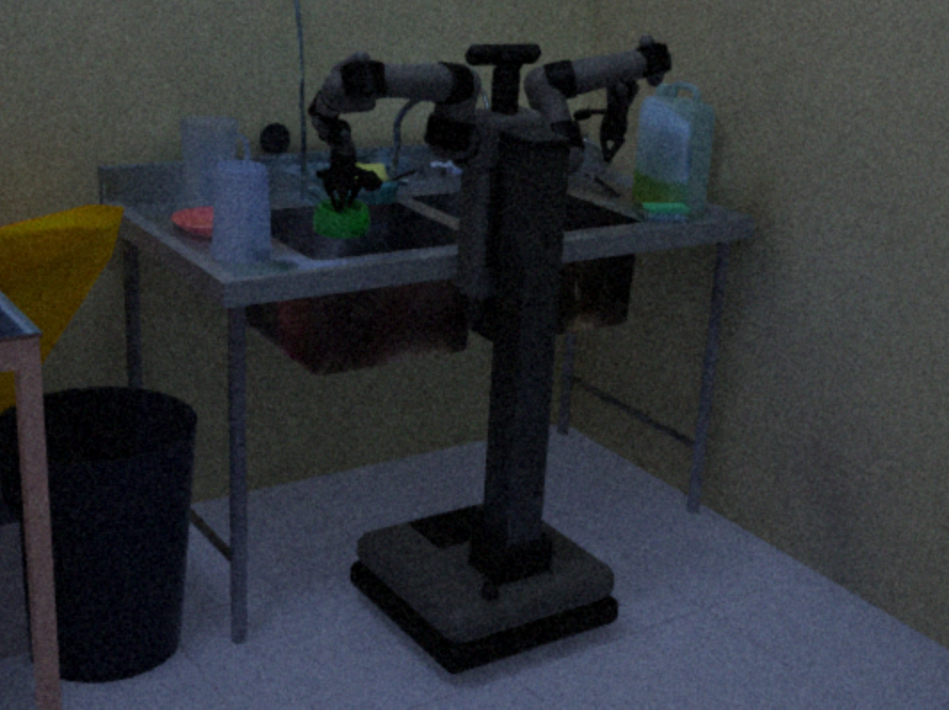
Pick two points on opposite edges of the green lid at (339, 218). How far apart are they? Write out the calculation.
Real size ≈ 12.6 cm
Opposite edges: (313, 218), (370, 218)
Size in the image = 370 − 313 = 57 px
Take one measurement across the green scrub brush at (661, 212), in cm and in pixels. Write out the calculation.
Real size ≈ 13.6 cm
Opposite edges: (637, 212), (688, 212)
Size in the image = 688 − 637 = 51 px
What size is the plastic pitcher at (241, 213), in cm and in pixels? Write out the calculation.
Real size ≈ 22.8 cm
Opposite edges: (241, 160), (241, 263)
Size in the image = 263 − 160 = 103 px
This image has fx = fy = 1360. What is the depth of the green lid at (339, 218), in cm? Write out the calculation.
Distance from the camera = focal length × real size / size in the image = 1360 × 12.6 / 57 = 300.6 cm
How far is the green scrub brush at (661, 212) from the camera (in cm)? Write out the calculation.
Distance from the camera = focal length × real size / size in the image = 1360 × 13.6 / 51 = 362.7 cm
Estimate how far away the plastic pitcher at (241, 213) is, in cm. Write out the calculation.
Distance from the camera = focal length × real size / size in the image = 1360 × 22.8 / 103 = 301.0 cm
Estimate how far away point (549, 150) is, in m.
2.845
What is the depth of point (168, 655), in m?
3.096
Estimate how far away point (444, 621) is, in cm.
304.0
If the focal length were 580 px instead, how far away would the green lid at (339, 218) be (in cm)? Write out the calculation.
Distance from the camera = focal length × real size / size in the image = 580 × 12.6 / 57 = 128.2 cm
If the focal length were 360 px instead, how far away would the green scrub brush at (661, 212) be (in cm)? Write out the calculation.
Distance from the camera = focal length × real size / size in the image = 360 × 13.6 / 51 = 96.0 cm
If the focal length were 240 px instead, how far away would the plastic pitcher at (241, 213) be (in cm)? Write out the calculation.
Distance from the camera = focal length × real size / size in the image = 240 × 22.8 / 103 = 53.1 cm
